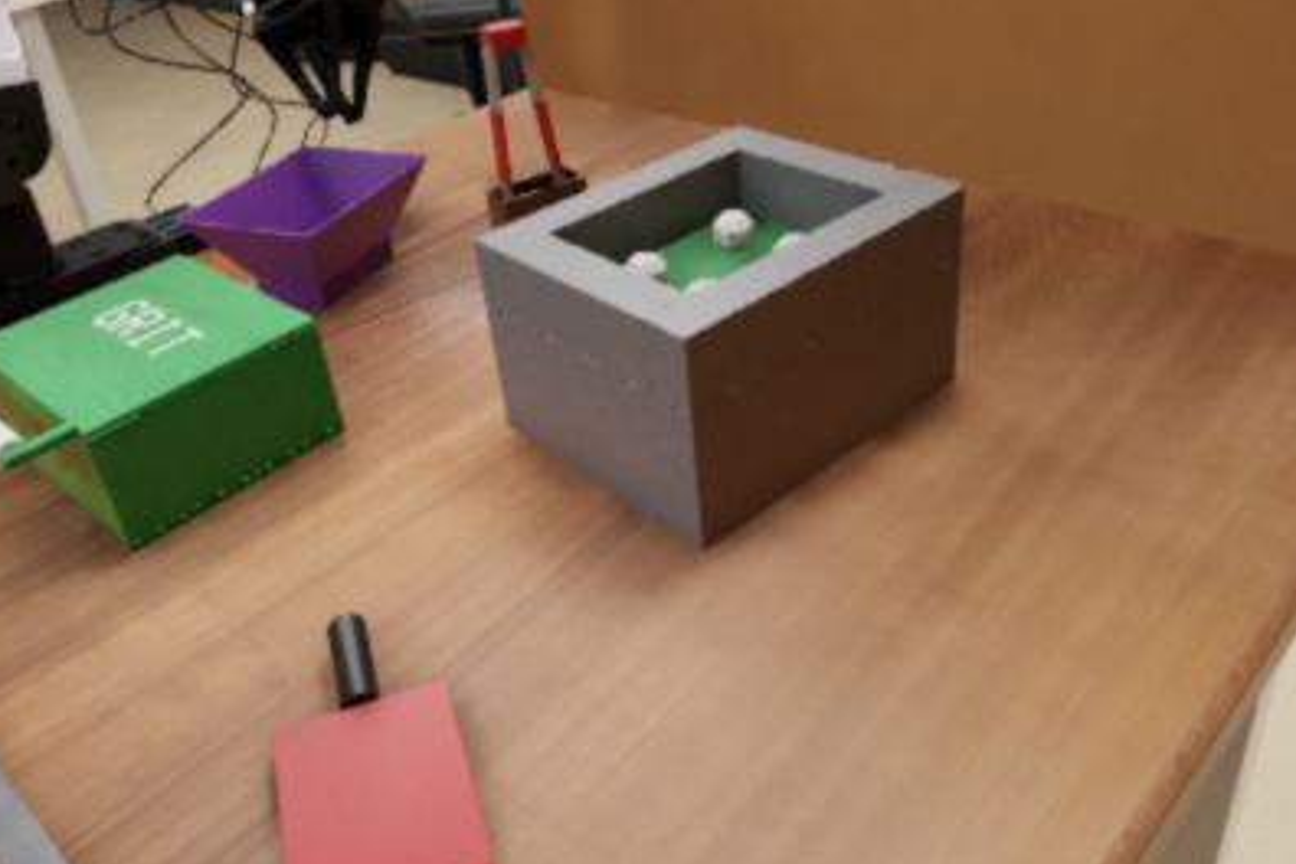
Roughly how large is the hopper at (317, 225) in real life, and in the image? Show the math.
Real size: about 14.1 cm
Edges: (244, 268), (421, 165)
Size in the image = sqrt((421 - 244)^2 + (268 - 165)^2) = 205 px
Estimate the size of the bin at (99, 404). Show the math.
Real size: about 16.2 cm
Edges: (6, 468), (317, 328)
Size in the image = sqrt((317 - 6)^2 + (468 - 328)^2) = 341 px
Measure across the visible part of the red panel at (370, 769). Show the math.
Real size: about 6.9 cm
Edges: (278, 794), (461, 746)
Size in the image = sqrt((461 - 278)^2 + (794 - 746)^2) = 189 px
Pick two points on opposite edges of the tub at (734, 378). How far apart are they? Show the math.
Real size: about 25.5 cm
Edges: (510, 428), (961, 236)
Size in the image = sqrt((961 - 510)^2 + (428 - 236)^2) = 490 px
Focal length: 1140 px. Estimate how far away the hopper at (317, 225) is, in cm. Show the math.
Depth = focal length * real size / size in the image = 1140 * 14.1 / 205 = 78.4 cm
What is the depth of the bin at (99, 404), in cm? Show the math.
Depth = focal length * real size / size in the image = 1140 * 16.2 / 341 = 54.2 cm
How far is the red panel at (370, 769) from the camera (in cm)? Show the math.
Depth = focal length * real size / size in the image = 1140 * 6.9 / 189 = 41.6 cm
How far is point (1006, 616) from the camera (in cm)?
47.4
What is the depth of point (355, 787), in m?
0.425
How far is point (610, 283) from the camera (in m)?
0.517
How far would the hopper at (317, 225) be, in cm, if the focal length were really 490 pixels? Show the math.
Depth = focal length * real size / size in the image = 490 * 14.1 / 205 = 33.7 cm
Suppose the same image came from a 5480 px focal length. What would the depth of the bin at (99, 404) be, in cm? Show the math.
Depth = focal length * real size / size in the image = 5480 * 16.2 / 341 = 260.3 cm
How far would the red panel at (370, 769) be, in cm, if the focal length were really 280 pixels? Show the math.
Depth = focal length * real size / size in the image = 280 * 6.9 / 189 = 10.2 cm
